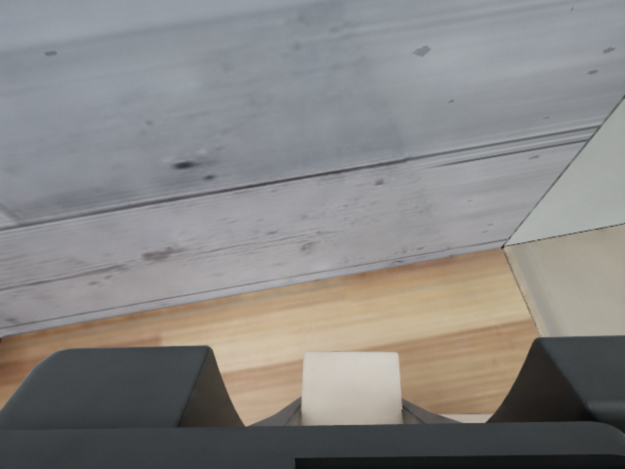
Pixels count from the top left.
Question: Along the viewing direction, how far away is pixel (361,206)?
Answer: About 202 millimetres

Question: Which would the camera see as farther away: pixel (406,117) or pixel (34,345)?
Answer: Pixel (34,345)

Question: how far away is pixel (276,45) from the camera in this shot
Answer: About 116 millimetres

Question: Pixel (526,254) nearer to the lens than pixel (455,168)? (Y/N)
Answer: N

